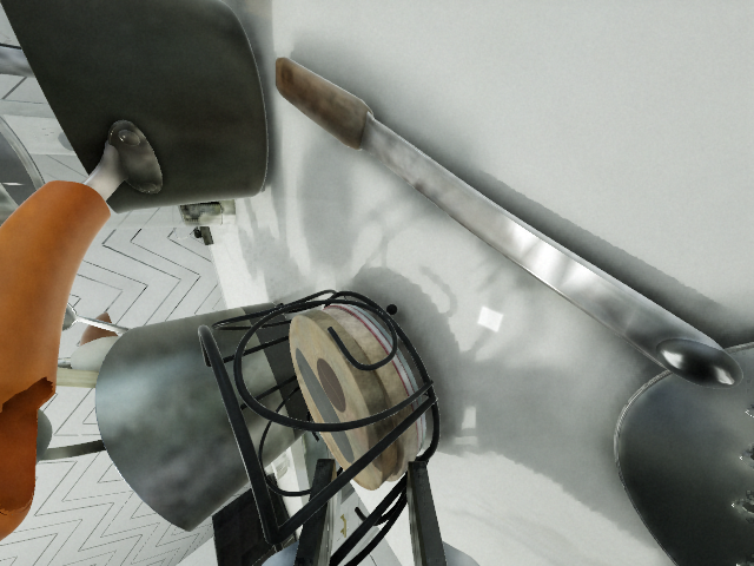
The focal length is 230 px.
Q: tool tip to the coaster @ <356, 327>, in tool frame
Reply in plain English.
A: My fingers reach the coaster @ <356, 327> once I move 8mm to the left, 50mm up and 34mm forward.
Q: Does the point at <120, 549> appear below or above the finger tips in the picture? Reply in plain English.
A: In the picture, the point at <120, 549> is below the finger tips.
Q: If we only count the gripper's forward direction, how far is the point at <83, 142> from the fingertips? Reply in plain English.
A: In the pointing direction, the distance still to close between the jaws and the point at <83, 142> is 83mm.
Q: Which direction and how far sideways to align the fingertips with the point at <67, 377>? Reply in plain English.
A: I need to move sideways to line up with the point at <67, 377>, and the move is 244mm to the left.
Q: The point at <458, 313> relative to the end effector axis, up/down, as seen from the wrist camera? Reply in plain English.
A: Looking through the wrist camera, the vertical separation between the gripper's forward line and the point at <458, 313> is 65mm up.
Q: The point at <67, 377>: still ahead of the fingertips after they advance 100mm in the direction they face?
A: No
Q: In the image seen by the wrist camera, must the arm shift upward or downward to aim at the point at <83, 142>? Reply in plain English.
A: To be aimed dead at the point at <83, 142>, I should move in my camera view up.
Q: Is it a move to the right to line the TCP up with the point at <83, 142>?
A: No
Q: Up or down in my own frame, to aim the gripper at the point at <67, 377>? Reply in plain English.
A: In gripper coordinates, pointing straight at the point at <67, 377> requires the gripper to move down.
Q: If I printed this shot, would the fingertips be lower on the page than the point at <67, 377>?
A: Yes.
